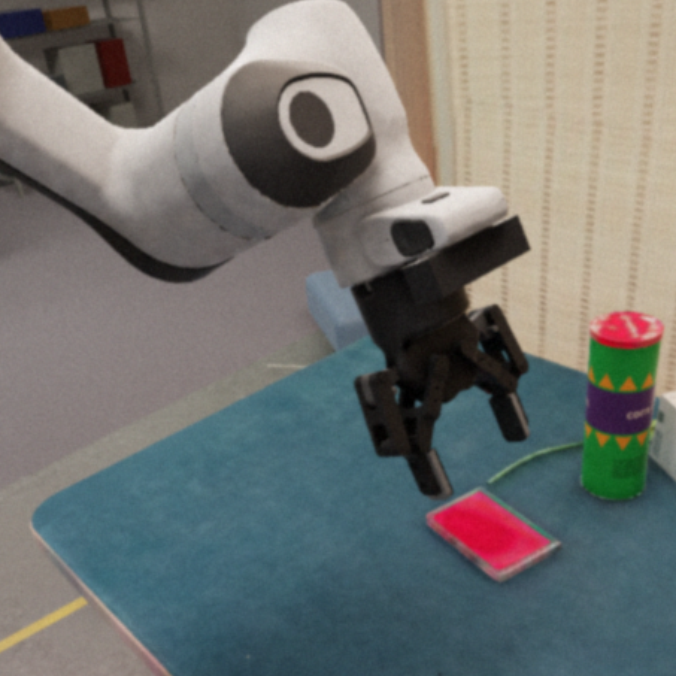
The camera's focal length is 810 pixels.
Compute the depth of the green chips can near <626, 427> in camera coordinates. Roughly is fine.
Roughly 87 cm

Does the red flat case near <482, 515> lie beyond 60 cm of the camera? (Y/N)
Y

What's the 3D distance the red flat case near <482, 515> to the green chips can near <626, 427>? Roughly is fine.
Roughly 18 cm

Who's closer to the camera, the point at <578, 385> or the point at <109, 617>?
The point at <109, 617>

